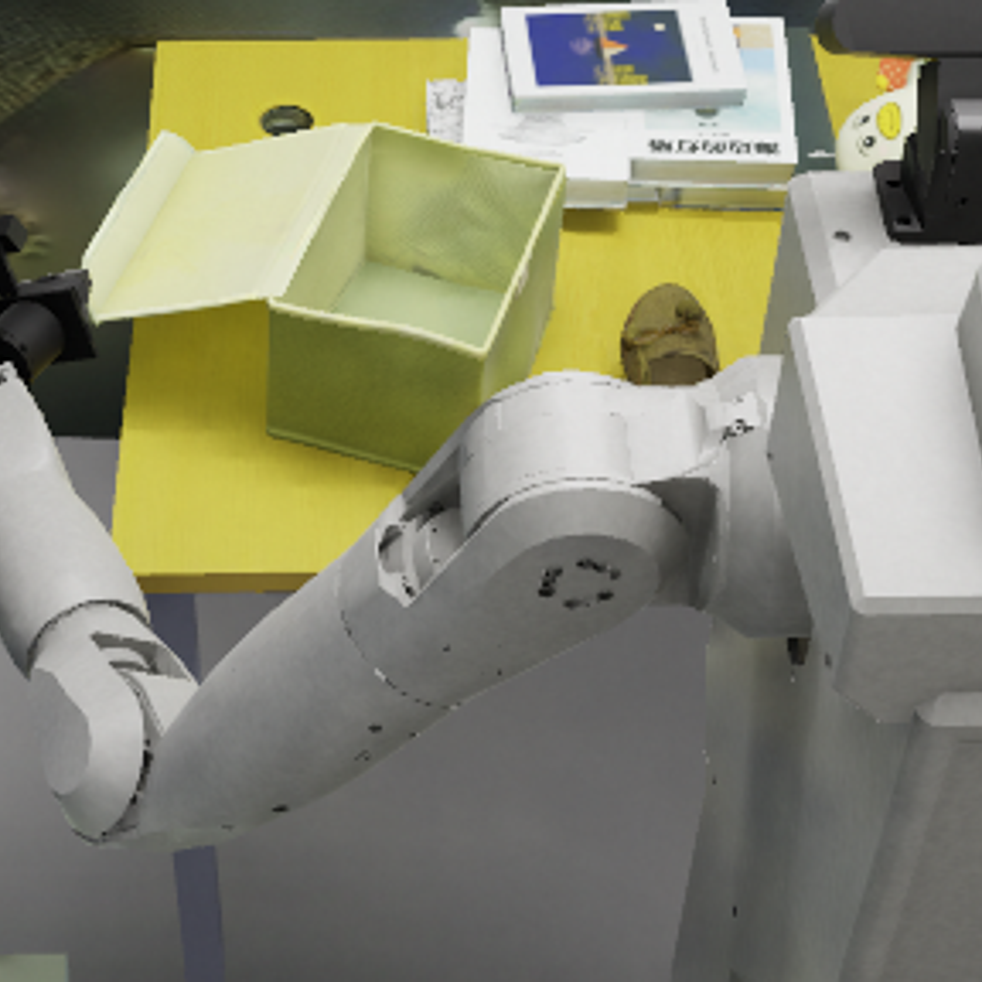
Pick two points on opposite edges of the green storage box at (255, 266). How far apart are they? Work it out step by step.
True span: about 41.5 cm
Opposite edges: (95, 232), (544, 329)
Span in pixels = sqrt((544 - 95)^2 + (329 - 232)^2) = 459 px
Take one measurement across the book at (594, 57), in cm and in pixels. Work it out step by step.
True span: about 23.8 cm
Opposite edges: (504, 61), (739, 53)
Span in pixels = sqrt((739 - 504)^2 + (61 - 53)^2) = 235 px
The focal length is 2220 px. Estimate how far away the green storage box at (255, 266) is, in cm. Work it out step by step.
Depth = focal length * true span / span in pixels = 2220 * 41.5 / 459 = 200.7 cm
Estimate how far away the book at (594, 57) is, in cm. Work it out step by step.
Depth = focal length * true span / span in pixels = 2220 * 23.8 / 235 = 224.8 cm
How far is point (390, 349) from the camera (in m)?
1.88
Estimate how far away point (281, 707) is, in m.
1.31
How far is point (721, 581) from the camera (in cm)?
117.5
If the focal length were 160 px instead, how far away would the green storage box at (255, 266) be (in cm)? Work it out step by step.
Depth = focal length * true span / span in pixels = 160 * 41.5 / 459 = 14.5 cm
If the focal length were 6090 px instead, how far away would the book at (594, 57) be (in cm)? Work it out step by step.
Depth = focal length * true span / span in pixels = 6090 * 23.8 / 235 = 616.8 cm
